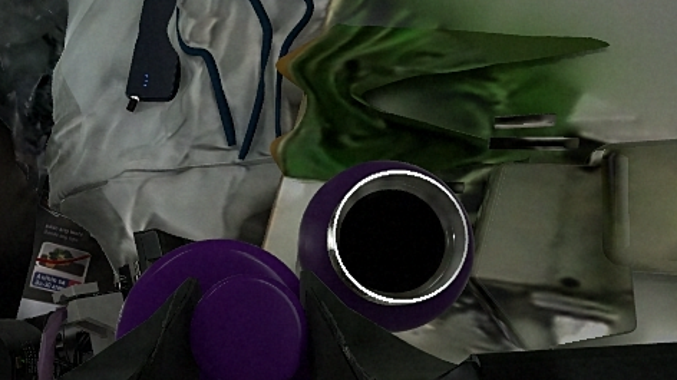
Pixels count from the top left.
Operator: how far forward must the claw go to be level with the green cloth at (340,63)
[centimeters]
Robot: Roughly 37.4 centimeters
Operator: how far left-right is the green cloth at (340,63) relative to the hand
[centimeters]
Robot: Right 9.8 centimeters
